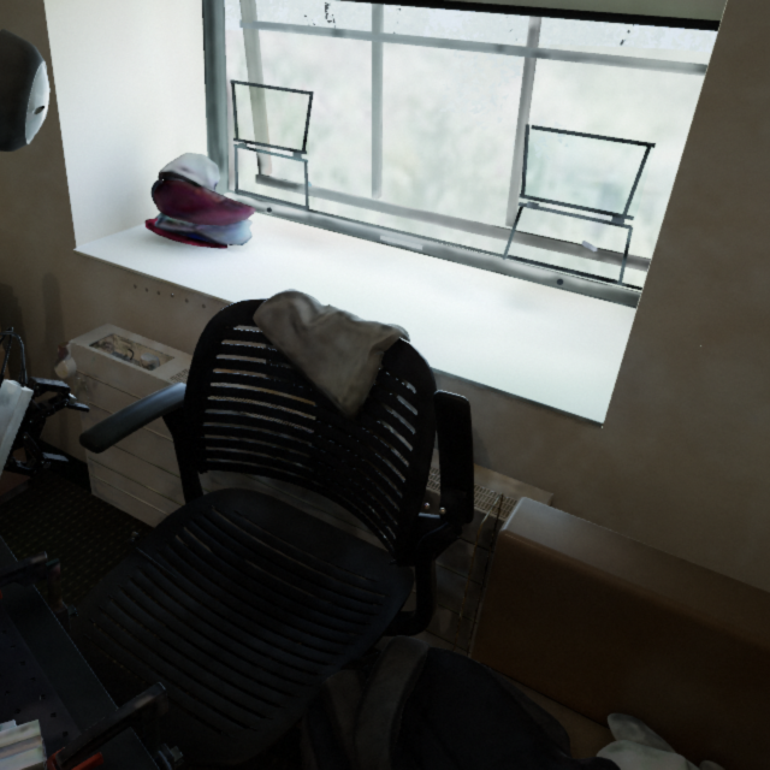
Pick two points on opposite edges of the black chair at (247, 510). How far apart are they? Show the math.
Actual span ~ 55.5 cm
Opposite edges: (131, 404), (385, 636)
Span in pixels = sqrt((385 - 131)**2 + (636 - 404)**2) = 344 px
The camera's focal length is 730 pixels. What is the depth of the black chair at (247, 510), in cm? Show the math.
Distance from the camera = focal length * actual span / span in pixels = 730 * 55.5 / 344 = 117.8 cm
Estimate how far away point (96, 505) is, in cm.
205.8
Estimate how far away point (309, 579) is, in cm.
126.7
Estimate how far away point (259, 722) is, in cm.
99.8
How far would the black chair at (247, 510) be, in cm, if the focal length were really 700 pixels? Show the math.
Distance from the camera = focal length * actual span / span in pixels = 700 * 55.5 / 344 = 112.9 cm
